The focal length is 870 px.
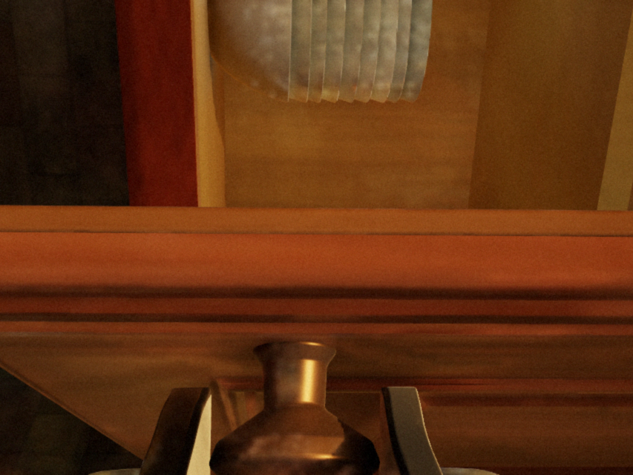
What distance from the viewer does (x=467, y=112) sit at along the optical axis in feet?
2.768

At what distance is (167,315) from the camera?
0.145 meters

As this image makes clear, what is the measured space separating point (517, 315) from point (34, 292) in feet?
0.264

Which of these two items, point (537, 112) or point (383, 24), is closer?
point (383, 24)

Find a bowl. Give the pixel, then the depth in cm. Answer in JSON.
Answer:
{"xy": [371, 16], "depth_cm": 56.9}

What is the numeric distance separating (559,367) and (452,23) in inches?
26.39

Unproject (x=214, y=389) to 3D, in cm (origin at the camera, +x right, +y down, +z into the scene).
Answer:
(-2.4, 3.6, 20.3)

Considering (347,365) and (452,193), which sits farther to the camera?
(452,193)

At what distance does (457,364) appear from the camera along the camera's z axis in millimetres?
176

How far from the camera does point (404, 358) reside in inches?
6.70

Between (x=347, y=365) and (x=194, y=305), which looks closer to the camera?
(x=194, y=305)

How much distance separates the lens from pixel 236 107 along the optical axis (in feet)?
2.724

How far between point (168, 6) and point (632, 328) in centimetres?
33.4

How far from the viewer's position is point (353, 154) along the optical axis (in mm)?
856

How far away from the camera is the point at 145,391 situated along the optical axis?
20.5 centimetres

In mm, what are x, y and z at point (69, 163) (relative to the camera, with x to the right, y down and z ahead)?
(-246, -74, 859)

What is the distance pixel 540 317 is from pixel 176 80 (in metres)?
0.332

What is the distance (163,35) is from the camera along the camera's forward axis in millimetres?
437
